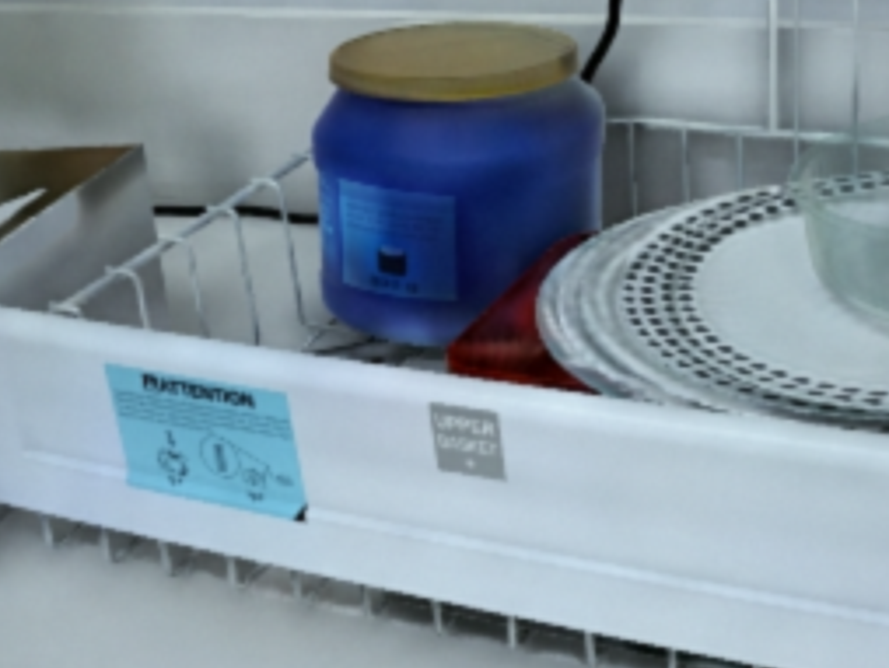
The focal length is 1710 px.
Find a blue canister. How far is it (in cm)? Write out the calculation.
Pixel: (390, 274)
Opposite edges: (319, 221), (601, 204)
Span in the image = √((601 − 319)² + (221 − 204)²) = 283 px
Physical span ≈ 16.2 cm
Distance = focal length × physical span / span in the image = 1710 × 16.2 / 283 = 97.9 cm
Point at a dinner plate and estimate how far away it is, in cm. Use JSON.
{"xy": [652, 327], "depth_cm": 80.0}
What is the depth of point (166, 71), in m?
1.20
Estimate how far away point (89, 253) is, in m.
0.91
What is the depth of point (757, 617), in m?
0.63
